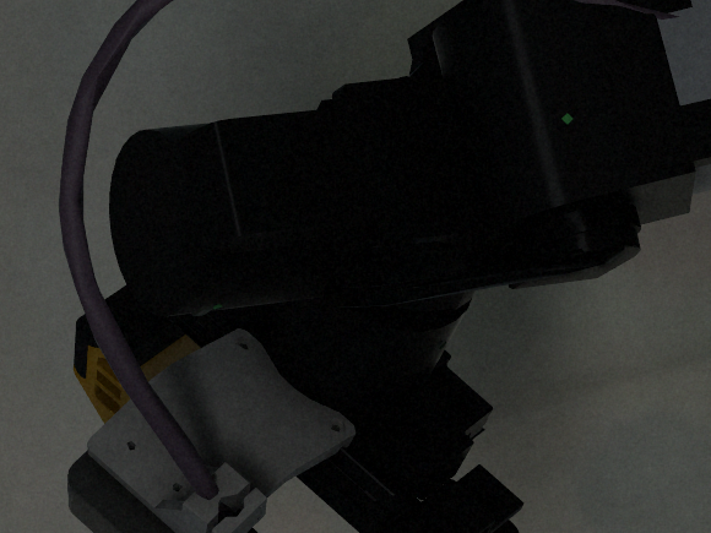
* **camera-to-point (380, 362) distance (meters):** 1.5
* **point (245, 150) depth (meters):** 1.5
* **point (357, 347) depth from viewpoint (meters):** 1.5
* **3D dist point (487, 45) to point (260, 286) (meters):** 0.1
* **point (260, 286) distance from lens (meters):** 1.5
